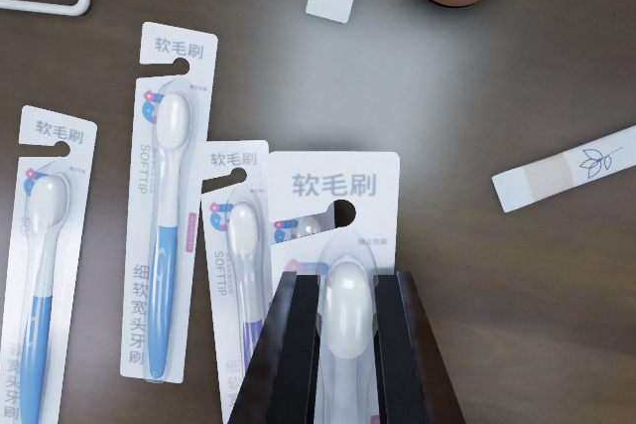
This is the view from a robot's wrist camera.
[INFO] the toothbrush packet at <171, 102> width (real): 1.6 inches
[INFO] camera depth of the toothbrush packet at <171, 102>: 7.5 inches
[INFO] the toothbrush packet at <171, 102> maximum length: 8.5 inches
